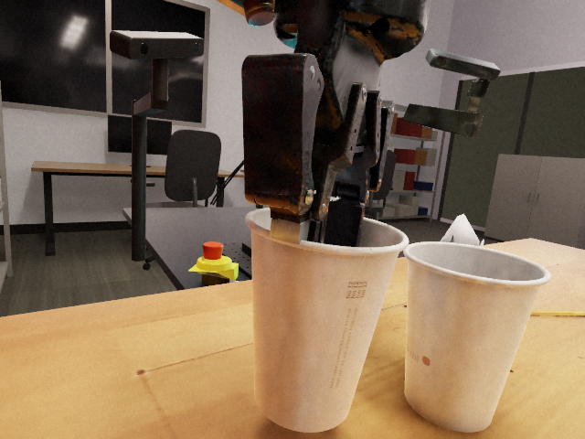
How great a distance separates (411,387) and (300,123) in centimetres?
21.5

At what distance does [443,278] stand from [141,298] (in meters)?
0.317

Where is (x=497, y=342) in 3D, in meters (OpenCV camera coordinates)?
(0.124, 0.074, 0.223)

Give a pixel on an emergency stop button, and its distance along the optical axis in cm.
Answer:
(211, 264), 70.9 cm

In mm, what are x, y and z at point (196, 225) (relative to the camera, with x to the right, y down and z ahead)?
(-342, 21, 1315)

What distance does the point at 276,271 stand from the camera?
18.1 centimetres

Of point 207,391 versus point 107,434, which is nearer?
point 107,434

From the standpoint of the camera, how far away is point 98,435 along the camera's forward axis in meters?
0.217

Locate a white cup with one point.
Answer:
(335,308)

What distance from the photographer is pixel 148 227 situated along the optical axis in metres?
1.231

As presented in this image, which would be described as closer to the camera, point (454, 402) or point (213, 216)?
point (454, 402)

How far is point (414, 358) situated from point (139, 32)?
1.814 ft

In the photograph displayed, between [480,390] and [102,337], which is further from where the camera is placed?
[102,337]

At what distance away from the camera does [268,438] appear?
0.225m

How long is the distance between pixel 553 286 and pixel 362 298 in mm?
534

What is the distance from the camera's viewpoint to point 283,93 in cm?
13.3

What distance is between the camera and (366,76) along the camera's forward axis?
190 mm

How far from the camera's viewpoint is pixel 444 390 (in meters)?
0.240

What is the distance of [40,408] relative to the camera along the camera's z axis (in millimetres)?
234
